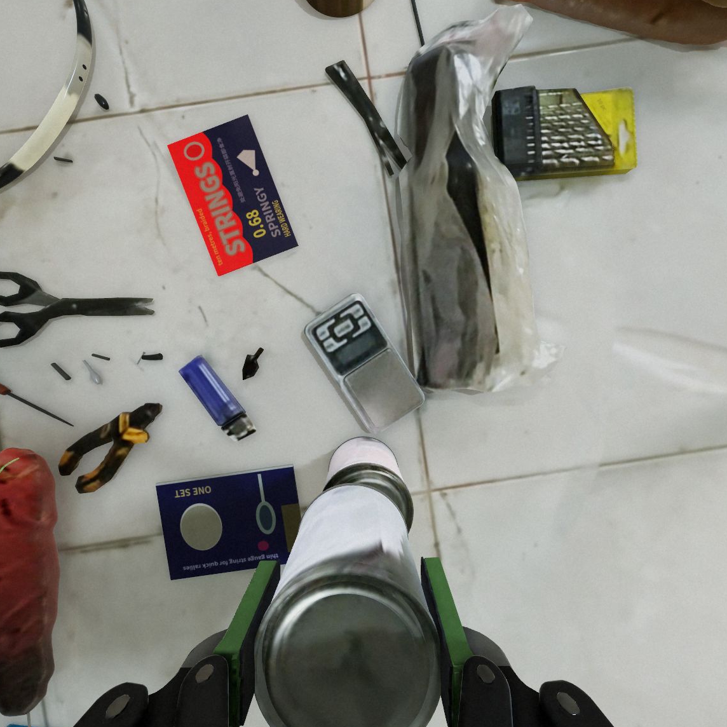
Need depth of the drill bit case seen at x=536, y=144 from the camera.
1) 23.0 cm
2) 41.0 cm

1) 23.0 cm

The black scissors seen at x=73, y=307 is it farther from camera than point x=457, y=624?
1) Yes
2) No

1) Yes

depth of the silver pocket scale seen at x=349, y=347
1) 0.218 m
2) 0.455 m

1) 0.218 m

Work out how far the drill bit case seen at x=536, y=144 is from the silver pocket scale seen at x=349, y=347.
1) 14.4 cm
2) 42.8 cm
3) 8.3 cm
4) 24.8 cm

4) 24.8 cm

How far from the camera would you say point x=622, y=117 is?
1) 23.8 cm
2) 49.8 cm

1) 23.8 cm

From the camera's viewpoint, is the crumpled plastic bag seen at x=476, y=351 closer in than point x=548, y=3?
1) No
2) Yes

2) Yes

